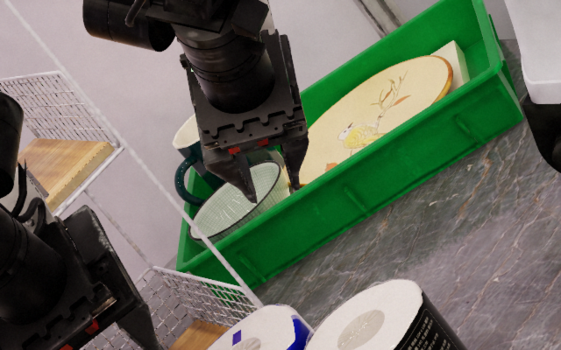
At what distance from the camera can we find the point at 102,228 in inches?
41.51

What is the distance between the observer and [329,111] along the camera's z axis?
63.55 inches

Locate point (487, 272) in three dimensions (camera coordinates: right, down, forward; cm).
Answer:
(16.7, 7.9, 122.9)

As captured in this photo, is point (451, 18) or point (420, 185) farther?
point (451, 18)

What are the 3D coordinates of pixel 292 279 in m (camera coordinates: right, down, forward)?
(0.011, 0.099, 1.448)

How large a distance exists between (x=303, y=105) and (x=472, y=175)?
30.7 cm

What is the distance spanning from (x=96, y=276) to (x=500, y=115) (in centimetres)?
50.8

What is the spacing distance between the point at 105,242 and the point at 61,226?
0.032m

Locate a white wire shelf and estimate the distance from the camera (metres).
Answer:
(174,293), 1.467 metres

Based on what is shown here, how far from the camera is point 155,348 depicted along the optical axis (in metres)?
1.043

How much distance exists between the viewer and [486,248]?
126.1 cm

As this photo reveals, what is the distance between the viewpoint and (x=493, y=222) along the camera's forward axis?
1288mm

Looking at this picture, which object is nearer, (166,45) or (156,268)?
(166,45)

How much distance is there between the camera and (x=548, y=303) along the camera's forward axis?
1.139m

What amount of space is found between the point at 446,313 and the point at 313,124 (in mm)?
434

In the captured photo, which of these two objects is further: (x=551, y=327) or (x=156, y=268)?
(x=156, y=268)

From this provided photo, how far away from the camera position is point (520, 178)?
132.0 centimetres

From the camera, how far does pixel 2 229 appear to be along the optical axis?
95.4 centimetres
